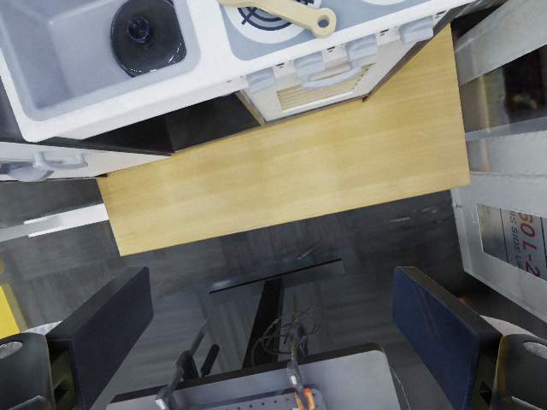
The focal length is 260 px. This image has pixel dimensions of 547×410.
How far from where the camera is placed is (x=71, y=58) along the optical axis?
1.333ft

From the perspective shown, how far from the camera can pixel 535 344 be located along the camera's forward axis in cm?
5.1

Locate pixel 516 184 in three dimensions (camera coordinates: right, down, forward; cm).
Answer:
(72.1, -6.0, 77.1)

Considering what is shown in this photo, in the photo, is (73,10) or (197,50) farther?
(73,10)

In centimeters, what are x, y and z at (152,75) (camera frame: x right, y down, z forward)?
(-15.0, -16.1, 32.3)

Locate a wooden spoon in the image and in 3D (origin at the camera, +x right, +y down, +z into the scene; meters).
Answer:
[304,20], at (0.035, -0.205, 0.290)

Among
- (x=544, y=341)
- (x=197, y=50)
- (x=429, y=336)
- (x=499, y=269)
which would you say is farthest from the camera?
(x=499, y=269)

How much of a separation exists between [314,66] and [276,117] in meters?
0.374

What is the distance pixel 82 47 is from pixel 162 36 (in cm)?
14.1

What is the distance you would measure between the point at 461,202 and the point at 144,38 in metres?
1.202

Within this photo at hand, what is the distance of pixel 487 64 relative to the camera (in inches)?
30.31

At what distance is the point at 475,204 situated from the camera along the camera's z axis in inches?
38.59

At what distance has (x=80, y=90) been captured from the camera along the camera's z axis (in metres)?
0.412

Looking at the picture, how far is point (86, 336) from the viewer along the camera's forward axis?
6.1cm

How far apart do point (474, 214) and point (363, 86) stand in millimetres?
744

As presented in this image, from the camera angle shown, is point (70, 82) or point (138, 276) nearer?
point (138, 276)

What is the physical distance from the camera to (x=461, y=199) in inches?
41.78

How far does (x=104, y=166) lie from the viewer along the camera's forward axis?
703 mm
